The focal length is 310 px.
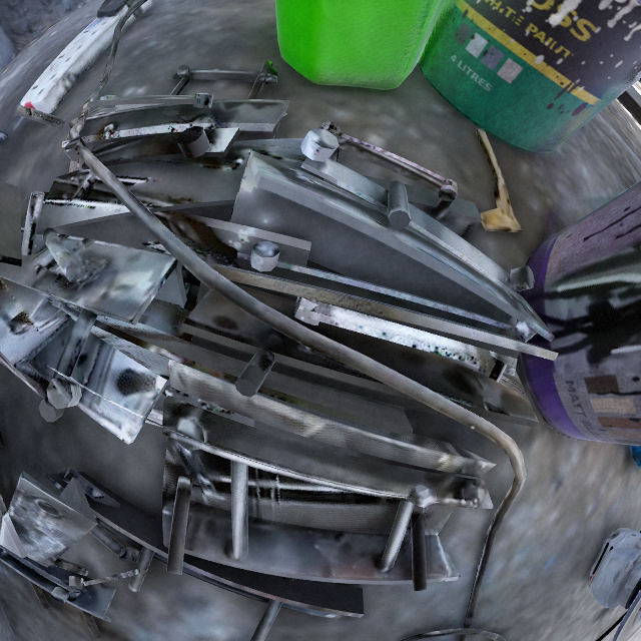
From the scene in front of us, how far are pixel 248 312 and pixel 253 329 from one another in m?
0.01

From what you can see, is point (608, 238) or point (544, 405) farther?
point (544, 405)

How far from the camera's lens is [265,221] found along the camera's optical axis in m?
0.13

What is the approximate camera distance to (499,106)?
0.589ft

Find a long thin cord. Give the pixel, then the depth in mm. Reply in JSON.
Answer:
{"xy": [281, 324], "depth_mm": 109}

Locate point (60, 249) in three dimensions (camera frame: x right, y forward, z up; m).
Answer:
(-0.112, 0.099, 0.030)

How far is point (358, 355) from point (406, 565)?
13.2 cm

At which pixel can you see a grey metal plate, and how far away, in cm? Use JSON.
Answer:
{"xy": [447, 273], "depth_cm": 11.5}

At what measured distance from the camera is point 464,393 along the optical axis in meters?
0.12

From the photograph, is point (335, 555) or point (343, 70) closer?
point (335, 555)

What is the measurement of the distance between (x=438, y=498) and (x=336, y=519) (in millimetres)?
60

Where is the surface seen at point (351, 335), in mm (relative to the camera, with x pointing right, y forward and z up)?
(13, 132, -6)

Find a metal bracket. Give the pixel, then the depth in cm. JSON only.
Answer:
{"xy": [34, 510], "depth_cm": 7.9}

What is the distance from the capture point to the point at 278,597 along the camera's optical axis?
4.54 inches

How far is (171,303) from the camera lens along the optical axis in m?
0.16

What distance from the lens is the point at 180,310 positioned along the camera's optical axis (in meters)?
0.16

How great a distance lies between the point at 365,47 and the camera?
0.15 meters

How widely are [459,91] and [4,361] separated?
365mm

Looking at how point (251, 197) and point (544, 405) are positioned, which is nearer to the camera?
point (251, 197)

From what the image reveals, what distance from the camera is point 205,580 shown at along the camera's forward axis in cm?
13.6
